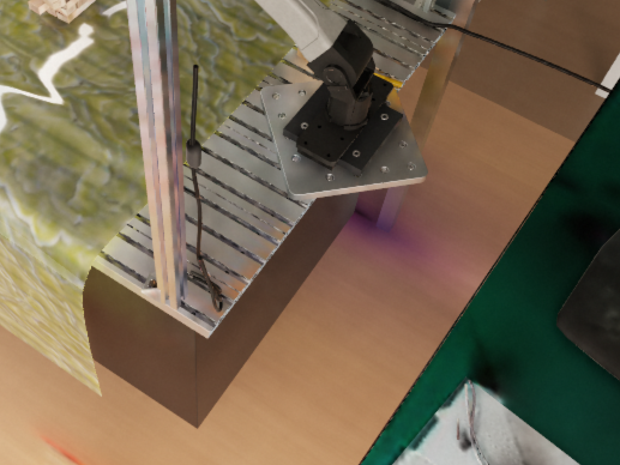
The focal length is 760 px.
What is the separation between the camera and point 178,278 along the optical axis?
97.0 cm

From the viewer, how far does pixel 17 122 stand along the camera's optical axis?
1.174 m

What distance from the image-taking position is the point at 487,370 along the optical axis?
1.037 m

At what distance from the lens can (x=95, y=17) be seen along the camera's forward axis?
4.328 feet

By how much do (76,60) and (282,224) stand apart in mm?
464

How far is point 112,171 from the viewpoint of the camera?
1.143 meters

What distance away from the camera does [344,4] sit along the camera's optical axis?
1411 millimetres

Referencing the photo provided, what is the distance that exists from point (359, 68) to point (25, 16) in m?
0.619

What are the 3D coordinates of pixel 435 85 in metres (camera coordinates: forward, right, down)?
(1.585, 0.259, -0.303)

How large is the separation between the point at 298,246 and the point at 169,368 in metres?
0.361

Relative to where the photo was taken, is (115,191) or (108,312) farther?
(108,312)

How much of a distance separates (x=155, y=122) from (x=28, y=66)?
0.635m

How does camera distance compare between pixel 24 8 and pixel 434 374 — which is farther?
pixel 24 8

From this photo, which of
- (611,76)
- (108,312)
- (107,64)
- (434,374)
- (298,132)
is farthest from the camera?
(611,76)

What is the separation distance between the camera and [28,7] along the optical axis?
131.4 centimetres

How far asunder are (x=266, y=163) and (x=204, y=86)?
18.7 centimetres

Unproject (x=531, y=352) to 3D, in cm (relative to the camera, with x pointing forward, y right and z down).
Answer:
(106.0, 30.4, 16.6)

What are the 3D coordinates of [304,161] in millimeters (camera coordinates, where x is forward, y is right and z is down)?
(1178, -9, -110)

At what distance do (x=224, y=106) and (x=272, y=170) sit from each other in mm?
150

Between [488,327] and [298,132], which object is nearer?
[488,327]

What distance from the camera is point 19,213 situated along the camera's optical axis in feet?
3.553

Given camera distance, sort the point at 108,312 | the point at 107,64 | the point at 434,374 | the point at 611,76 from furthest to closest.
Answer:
the point at 611,76 > the point at 108,312 > the point at 107,64 > the point at 434,374

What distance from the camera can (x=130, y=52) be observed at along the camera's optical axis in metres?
1.284
